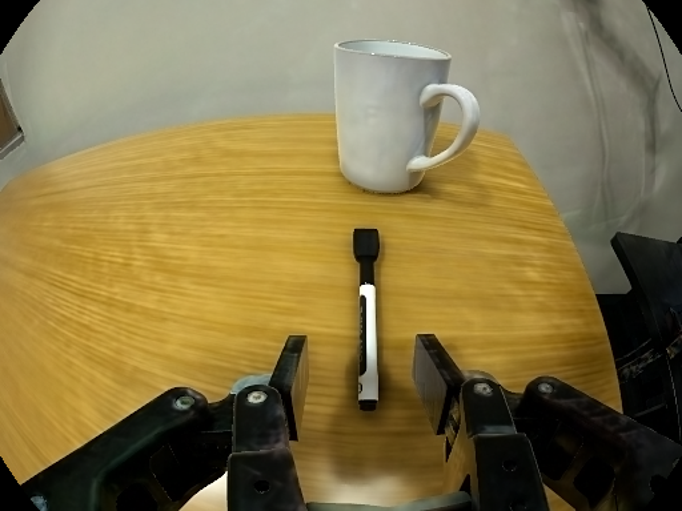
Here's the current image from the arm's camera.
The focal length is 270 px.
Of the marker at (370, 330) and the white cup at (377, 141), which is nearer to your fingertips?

the marker

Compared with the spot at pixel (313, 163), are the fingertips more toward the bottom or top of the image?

bottom

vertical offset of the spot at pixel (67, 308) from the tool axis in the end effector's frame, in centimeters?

2 cm down

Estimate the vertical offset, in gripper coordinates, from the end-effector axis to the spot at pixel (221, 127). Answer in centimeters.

19 cm up

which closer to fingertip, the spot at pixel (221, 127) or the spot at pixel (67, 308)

the spot at pixel (67, 308)

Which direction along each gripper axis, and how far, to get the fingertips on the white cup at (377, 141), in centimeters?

2 cm to the right, 11 cm up, 10 cm forward

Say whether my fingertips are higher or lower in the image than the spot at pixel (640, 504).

higher

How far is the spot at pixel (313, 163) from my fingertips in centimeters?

21 cm

